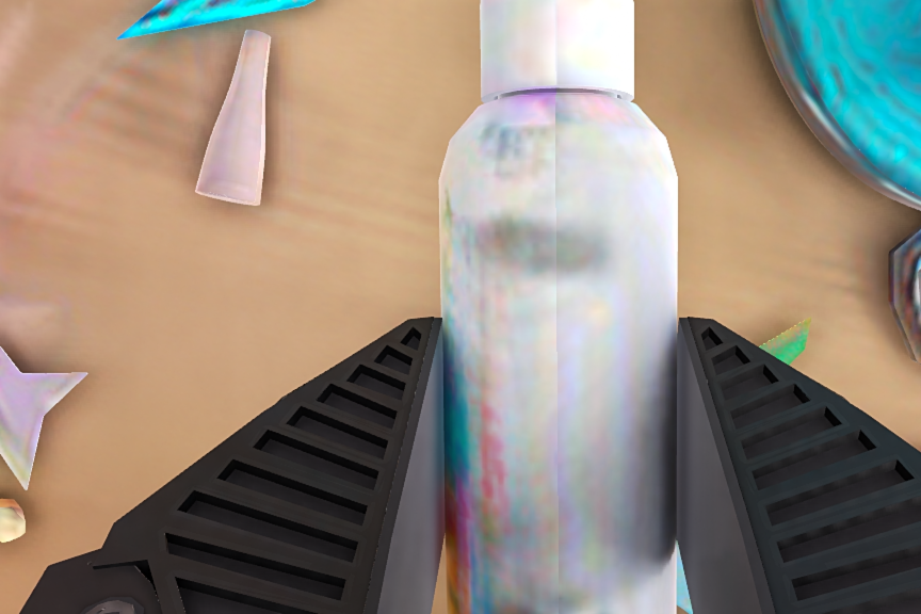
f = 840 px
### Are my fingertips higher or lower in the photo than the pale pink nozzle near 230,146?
lower

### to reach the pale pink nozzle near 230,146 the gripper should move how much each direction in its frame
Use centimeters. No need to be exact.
left by 7 / up by 1 / forward by 7

